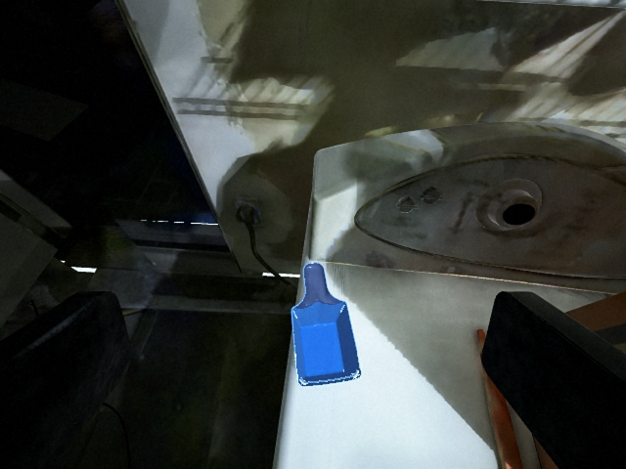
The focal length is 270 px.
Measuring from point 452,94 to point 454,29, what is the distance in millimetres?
113

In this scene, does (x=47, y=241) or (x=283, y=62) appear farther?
(x=47, y=241)

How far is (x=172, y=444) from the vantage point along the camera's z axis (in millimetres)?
998

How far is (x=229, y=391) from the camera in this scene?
1.093m

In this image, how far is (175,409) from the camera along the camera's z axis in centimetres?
105.4

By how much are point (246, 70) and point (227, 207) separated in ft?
1.446

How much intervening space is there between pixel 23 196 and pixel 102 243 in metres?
0.356

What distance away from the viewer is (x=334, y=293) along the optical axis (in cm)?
34.2

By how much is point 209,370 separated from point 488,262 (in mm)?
1152

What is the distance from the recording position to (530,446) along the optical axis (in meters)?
0.265

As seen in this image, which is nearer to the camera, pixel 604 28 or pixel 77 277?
pixel 604 28

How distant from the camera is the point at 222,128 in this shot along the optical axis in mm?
606

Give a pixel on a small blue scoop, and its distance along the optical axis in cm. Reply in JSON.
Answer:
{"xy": [330, 365], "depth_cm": 29.7}

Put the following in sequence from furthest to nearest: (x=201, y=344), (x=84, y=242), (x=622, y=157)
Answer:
(x=84, y=242), (x=201, y=344), (x=622, y=157)

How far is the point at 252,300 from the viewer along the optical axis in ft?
4.034

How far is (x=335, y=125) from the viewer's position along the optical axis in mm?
588

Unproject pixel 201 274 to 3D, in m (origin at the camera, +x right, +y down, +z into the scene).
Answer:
(-0.527, 0.186, 1.276)

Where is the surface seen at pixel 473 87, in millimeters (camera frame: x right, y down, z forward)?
(301, -276, 508)
